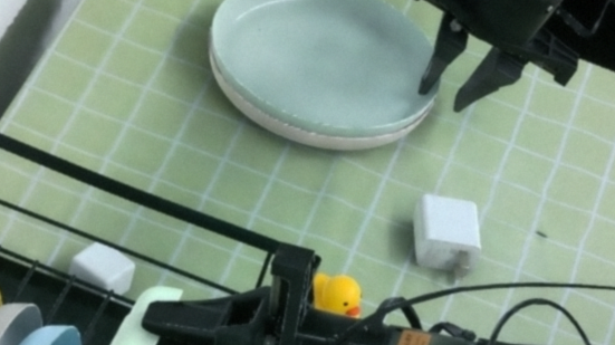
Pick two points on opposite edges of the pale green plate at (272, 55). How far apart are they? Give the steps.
Real size ~ 18.4 cm
Edge pixels: (213, 20), (436, 94)
Size in the image = sqrt((436 - 213)**2 + (94 - 20)**2) = 235 px
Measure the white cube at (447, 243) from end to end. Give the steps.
Real size ~ 5.8 cm
Edge pixels: (444, 196), (449, 270)
Size in the image = sqrt((449 - 444)**2 + (270 - 196)**2) = 74 px
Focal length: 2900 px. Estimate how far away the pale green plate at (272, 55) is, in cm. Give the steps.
Depth = focal length * real size / size in the image = 2900 * 18.4 / 235 = 227.1 cm
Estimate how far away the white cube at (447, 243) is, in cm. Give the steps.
Depth = focal length * real size / size in the image = 2900 * 5.8 / 74 = 227.3 cm
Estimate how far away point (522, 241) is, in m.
2.196
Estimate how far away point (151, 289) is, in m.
1.705
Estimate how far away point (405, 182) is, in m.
2.216
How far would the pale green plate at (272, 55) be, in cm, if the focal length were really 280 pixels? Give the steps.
Depth = focal length * real size / size in the image = 280 * 18.4 / 235 = 21.9 cm
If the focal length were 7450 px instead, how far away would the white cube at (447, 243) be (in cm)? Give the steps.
Depth = focal length * real size / size in the image = 7450 * 5.8 / 74 = 583.9 cm
